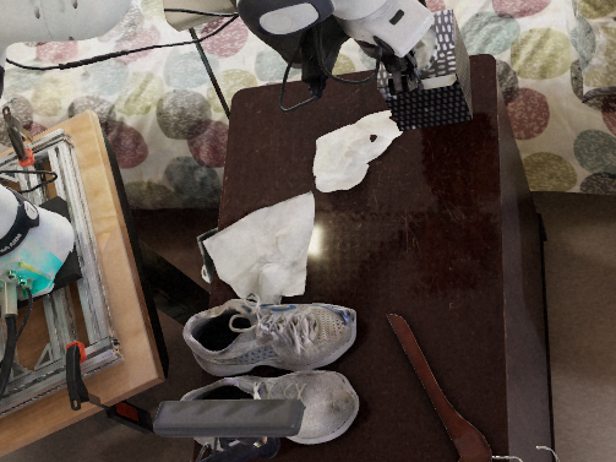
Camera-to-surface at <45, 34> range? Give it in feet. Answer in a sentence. It's 3.4 feet away.
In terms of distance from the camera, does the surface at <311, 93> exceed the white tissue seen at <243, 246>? no
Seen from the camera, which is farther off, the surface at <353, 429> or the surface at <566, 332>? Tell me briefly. Probably the surface at <566, 332>.
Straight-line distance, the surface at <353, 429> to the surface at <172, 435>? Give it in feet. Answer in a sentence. The distance is about 1.2 feet.
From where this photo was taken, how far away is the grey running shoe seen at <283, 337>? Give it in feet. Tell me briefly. About 4.3 feet from the camera.
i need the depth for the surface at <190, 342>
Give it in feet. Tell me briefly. Close to 4.3 feet.
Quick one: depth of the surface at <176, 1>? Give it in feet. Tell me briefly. Somewhere near 5.5 feet.
